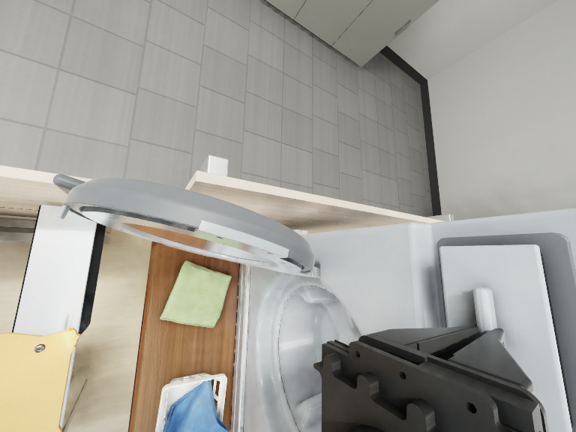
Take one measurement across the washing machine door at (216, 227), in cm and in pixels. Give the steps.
Real span: about 21.7 cm
Opposite edges: (57, 187), (313, 252)
Span in pixels = sqrt((313 - 57)^2 + (252 - 187)^2) = 264 px
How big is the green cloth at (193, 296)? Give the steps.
Real span: about 10.2 cm
Opposite edges: (172, 289), (222, 306)
Span in pixels = sqrt((222 - 172)^2 + (306 - 289)^2) = 53 px
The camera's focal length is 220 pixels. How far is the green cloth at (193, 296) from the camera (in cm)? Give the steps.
Distance from the camera = focal length * real span / span in pixels = 220 * 10.2 / 53 = 42.3 cm
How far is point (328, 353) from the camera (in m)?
0.110
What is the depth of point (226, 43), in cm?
153.8
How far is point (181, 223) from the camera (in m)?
0.135
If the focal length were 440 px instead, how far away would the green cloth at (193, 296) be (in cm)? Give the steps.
Distance from the camera = focal length * real span / span in pixels = 440 * 10.2 / 53 = 84.7 cm
